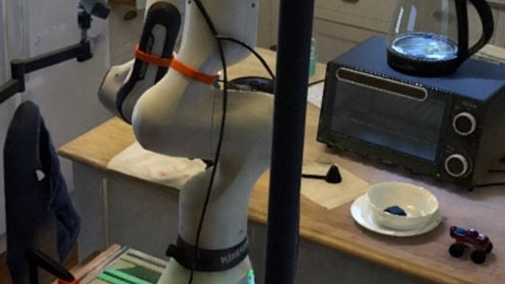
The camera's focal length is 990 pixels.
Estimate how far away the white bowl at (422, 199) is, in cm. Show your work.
Physical size ≈ 13.4 cm
Edges: (370, 205), (438, 205)
Apparent size = 438 − 370 = 68 px
Distance from the camera = focal length × physical size / apparent size = 990 × 13.4 / 68 = 195.1 cm
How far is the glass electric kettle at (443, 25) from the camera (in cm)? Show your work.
Physical size ≈ 20.5 cm
Edges: (391, 14), (492, 36)
Apparent size = √((492 − 391)² + (36 − 14)²) = 103 px
Distance from the camera = focal length × physical size / apparent size = 990 × 20.5 / 103 = 197.0 cm
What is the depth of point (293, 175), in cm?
105.9
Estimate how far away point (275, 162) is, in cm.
105.8
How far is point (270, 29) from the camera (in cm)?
377.7
